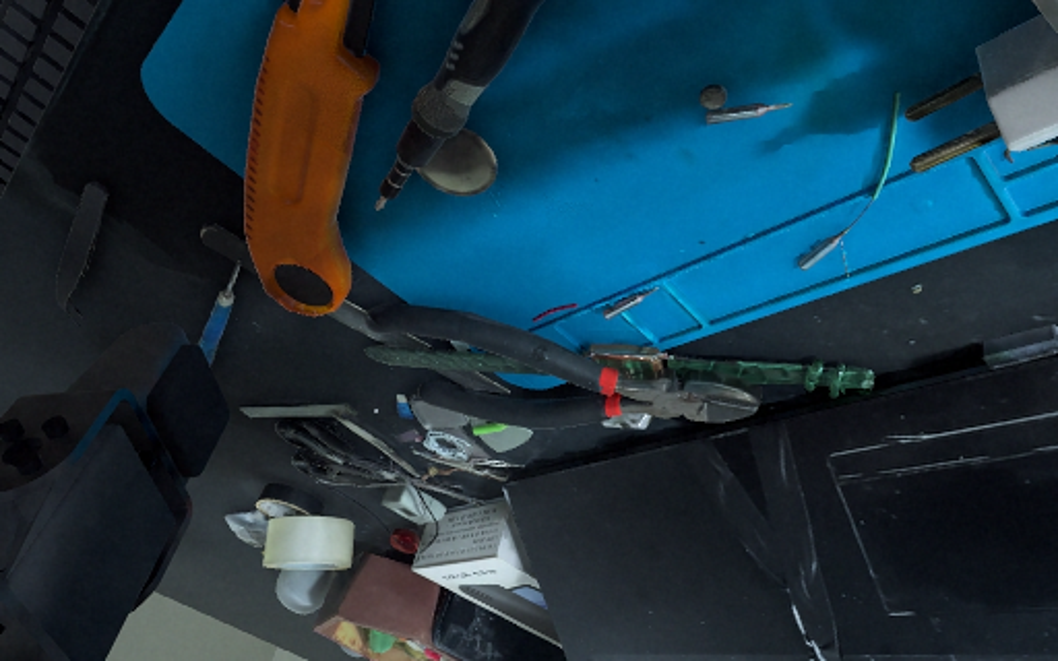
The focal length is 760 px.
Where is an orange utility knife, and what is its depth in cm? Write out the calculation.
Position in the image: (292, 180)
Endpoints: (248, 145), (350, 159)
Apparent span = √((350 - 248)² + (159 - 145)²) = 103 px
Actual span ≈ 3.2 cm
Depth = focal length × actual span / apparent span = 760 × 3.2 / 103 = 23.6 cm
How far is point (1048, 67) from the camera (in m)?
0.15
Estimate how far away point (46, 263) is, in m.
0.37
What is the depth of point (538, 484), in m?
0.39
